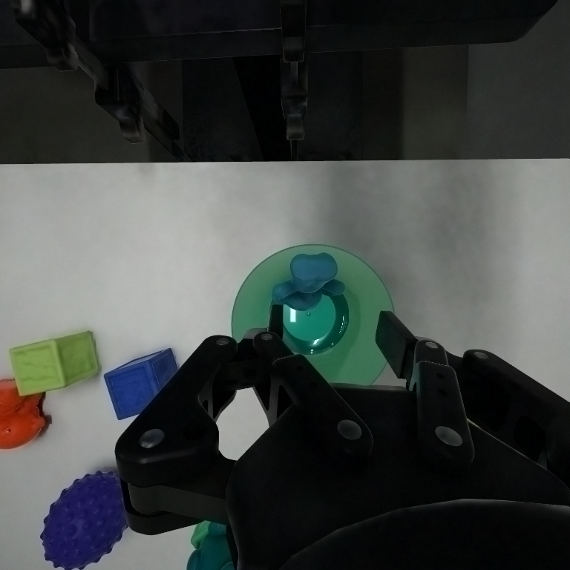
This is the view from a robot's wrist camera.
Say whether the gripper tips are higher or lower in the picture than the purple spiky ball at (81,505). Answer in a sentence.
In the picture, the gripper tips appear higher than the purple spiky ball at (81,505).
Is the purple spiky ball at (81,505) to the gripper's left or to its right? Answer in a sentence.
The purple spiky ball at (81,505) lies to the gripper's left.
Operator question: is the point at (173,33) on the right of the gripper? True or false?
false
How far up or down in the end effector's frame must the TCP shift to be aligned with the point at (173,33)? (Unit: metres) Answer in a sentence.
The TCP, moving up or down in the gripper frame to center on the point at (173,33), needs to go 0.198 metres up.
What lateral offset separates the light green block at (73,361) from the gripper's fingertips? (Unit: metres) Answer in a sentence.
Seen from the wrist camera, the light green block at (73,361) is offset from the fingertips by 0.269 metres left.
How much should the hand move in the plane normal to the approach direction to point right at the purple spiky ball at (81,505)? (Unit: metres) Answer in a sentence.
Aligning the claw with the purple spiky ball at (81,505) in gripper coordinates takes 0.242 metres left and 0.238 metres down.
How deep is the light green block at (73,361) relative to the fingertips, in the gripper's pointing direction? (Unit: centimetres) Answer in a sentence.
Counting only the direction the gripper points, the light green block at (73,361) is ahead of the jaw tips by 11.6 centimetres.
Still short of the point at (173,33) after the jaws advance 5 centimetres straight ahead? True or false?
true
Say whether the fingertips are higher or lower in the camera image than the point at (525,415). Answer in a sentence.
In the camera image, the fingertips appear higher than the point at (525,415).
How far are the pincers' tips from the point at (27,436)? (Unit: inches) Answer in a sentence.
The separation between the fingertips and the point at (27,436) measures 16.1 inches.
